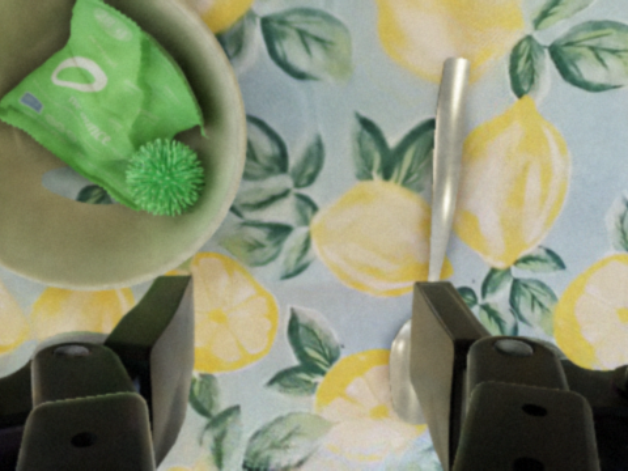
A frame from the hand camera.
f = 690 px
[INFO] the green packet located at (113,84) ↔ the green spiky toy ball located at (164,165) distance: 4.5 centimeters
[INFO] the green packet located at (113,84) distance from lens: 31.9 centimeters
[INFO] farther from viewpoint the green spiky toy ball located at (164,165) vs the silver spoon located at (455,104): the silver spoon
